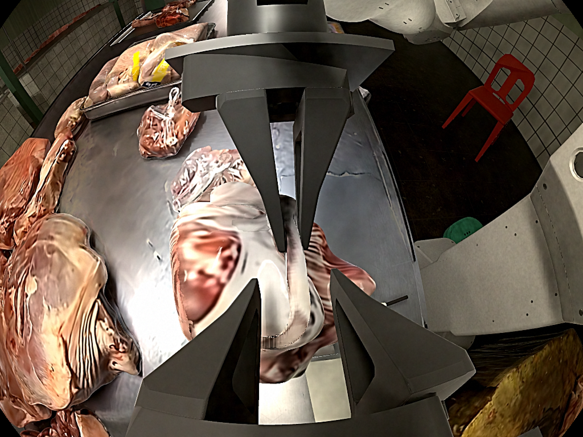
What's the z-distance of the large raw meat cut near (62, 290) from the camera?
~0.200 m
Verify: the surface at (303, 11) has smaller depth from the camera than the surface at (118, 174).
Yep
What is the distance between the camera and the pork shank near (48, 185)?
~0.356 m
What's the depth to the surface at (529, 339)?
~0.393 m
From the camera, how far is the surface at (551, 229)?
~0.163 m
